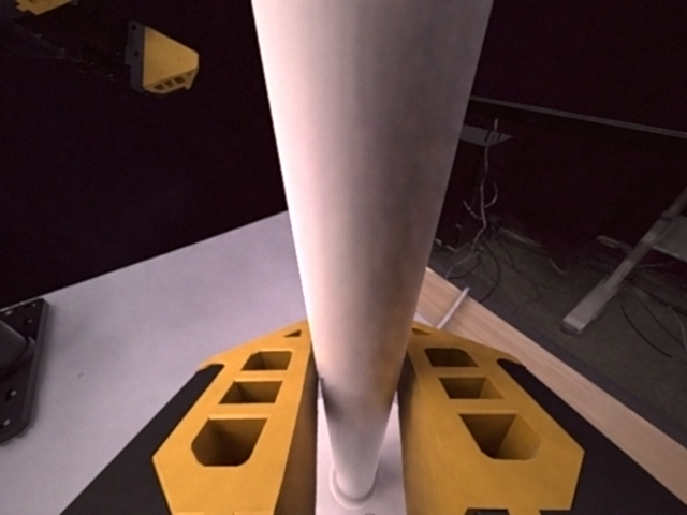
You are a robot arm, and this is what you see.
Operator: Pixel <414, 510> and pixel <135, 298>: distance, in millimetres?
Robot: ~459mm
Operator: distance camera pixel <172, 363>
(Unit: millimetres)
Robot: Its depth is about 319mm.
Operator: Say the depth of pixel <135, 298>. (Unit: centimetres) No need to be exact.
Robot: Estimated at 40cm.
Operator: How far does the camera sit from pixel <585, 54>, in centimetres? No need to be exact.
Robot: 96cm from the camera.
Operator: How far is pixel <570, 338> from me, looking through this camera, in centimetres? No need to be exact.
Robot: The depth is 105cm.
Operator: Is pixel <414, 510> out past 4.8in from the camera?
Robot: no
